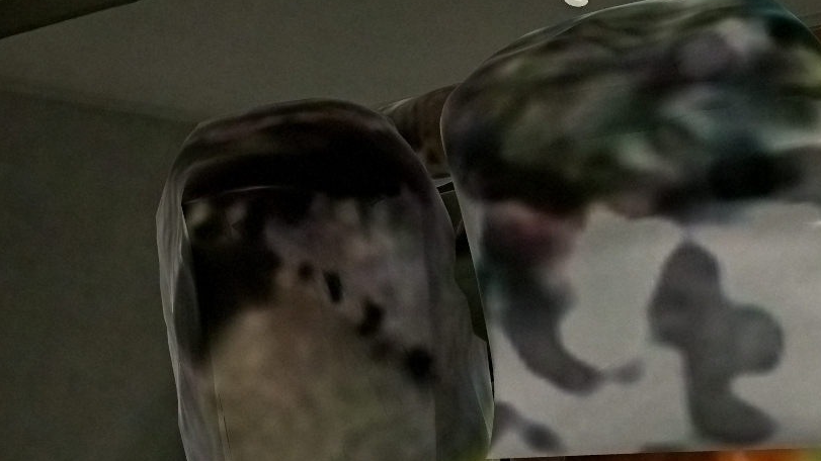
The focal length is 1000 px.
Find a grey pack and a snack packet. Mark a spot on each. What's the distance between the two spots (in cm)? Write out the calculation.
Grey pack: pixel (306, 365), depth ≈ 12.7 cm
Snack packet: pixel (662, 175), depth ≈ 11.1 cm
Offset across the image ≈ 4.6 cm
Depth offset = 12.7 - 11.1 = 1.6 cm
Straight-line distance = sqrt(offset across the image^2 + depth offset^2) = sqrt(4.6^2 + 1.6^2) = 4.9 cm
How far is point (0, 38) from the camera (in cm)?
9.7
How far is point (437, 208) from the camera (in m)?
0.144
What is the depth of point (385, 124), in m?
0.144
